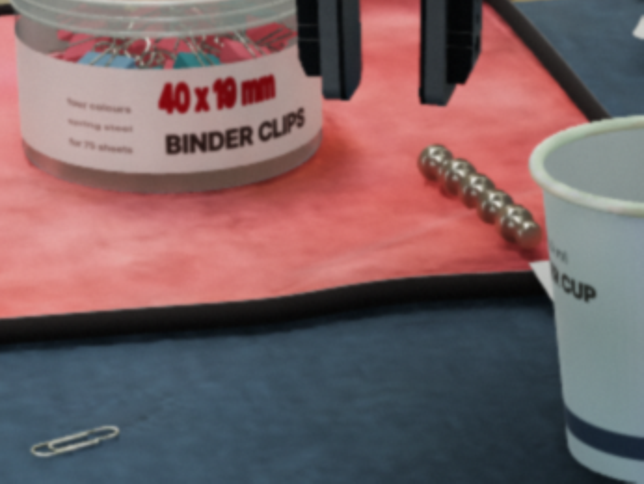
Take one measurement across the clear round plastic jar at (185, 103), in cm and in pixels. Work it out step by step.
Real size ≈ 10.2 cm
Edges: (18, 101), (321, 105)
Size in pixels = √((321 − 18)² + (105 − 101)²) = 303 px
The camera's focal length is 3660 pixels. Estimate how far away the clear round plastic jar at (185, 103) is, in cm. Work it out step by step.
Depth = focal length × real size ÷ size in pixels = 3660 × 10.2 ÷ 303 = 123.2 cm
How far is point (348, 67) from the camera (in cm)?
98.6
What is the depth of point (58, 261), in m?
1.154
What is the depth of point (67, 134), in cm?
121.5
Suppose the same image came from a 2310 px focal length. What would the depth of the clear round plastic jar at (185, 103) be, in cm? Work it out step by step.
Depth = focal length × real size ÷ size in pixels = 2310 × 10.2 ÷ 303 = 77.8 cm
